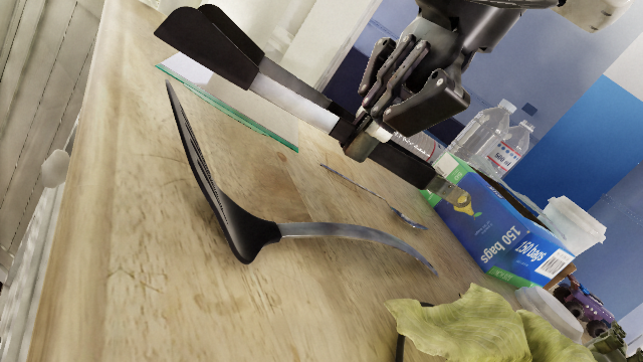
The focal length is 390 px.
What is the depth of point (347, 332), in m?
0.234
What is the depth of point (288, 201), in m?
0.324
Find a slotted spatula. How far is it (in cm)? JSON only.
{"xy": [250, 240], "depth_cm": 23.8}
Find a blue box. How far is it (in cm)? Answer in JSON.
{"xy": [504, 259], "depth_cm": 48.7}
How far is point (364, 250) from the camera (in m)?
0.336
